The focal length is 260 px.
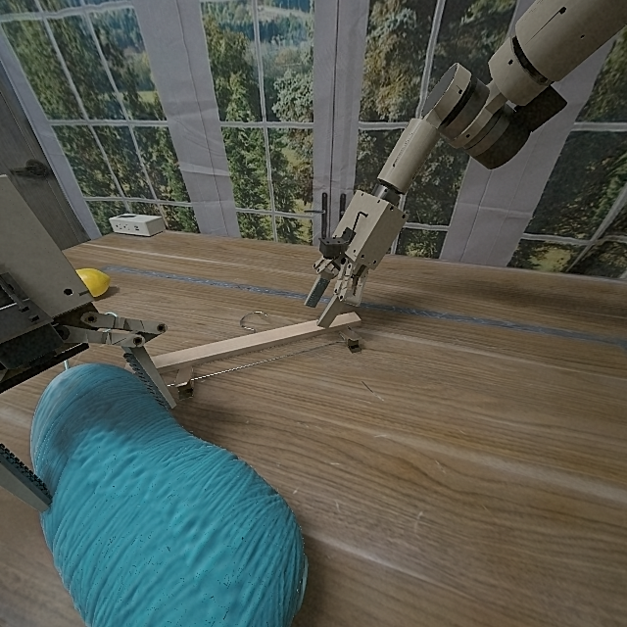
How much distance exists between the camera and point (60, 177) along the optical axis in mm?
836

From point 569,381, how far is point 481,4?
0.604 metres

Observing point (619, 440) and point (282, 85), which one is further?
point (282, 85)

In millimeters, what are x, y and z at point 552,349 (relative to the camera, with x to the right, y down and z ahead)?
(367, 55, 406)

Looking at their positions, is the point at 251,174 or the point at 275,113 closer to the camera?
the point at 275,113

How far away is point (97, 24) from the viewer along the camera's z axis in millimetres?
587

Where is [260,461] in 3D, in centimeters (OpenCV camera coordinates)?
(-5.5, 15.2, 27.1)

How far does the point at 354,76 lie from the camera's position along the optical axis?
1.719 ft

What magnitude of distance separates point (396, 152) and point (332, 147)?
33.3 centimetres

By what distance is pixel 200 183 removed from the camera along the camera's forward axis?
749 millimetres

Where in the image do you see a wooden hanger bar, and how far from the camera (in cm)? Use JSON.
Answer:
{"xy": [186, 359], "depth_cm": 37.2}

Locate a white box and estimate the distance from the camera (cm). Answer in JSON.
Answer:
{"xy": [140, 227], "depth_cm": 80.6}

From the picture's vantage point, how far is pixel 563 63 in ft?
0.769

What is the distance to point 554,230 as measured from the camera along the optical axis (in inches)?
22.49

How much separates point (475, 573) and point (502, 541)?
0.122ft

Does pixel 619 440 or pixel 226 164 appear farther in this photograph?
pixel 226 164

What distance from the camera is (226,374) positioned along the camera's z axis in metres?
0.366

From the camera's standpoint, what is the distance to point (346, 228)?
0.374 meters

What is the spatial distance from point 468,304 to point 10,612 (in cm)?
64.9
